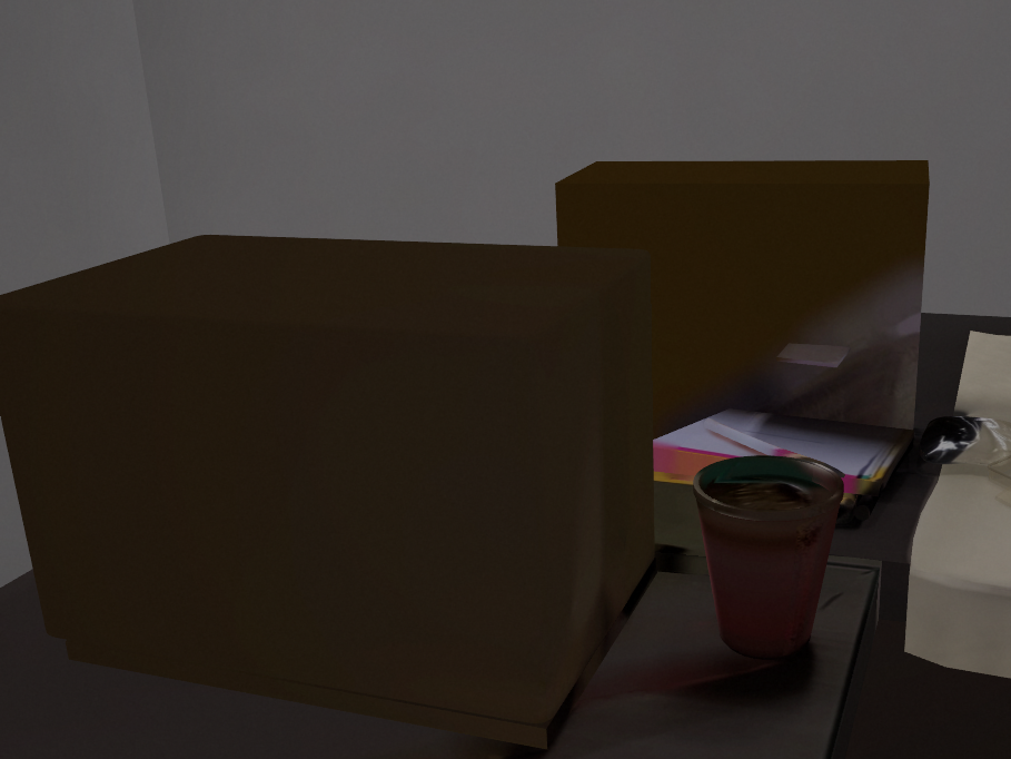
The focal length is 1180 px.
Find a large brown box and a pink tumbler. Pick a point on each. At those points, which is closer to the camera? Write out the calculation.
Large brown box: pixel (398, 400), depth: about 54.8 cm
Pink tumbler: pixel (789, 597), depth: about 63.4 cm
Compare the depths: 54.8 < 63.4
Answer: large brown box
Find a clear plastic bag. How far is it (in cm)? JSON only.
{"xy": [967, 437], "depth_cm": 90.3}
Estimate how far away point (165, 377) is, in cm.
59.2
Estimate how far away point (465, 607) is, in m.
0.57
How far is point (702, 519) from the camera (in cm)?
64.3
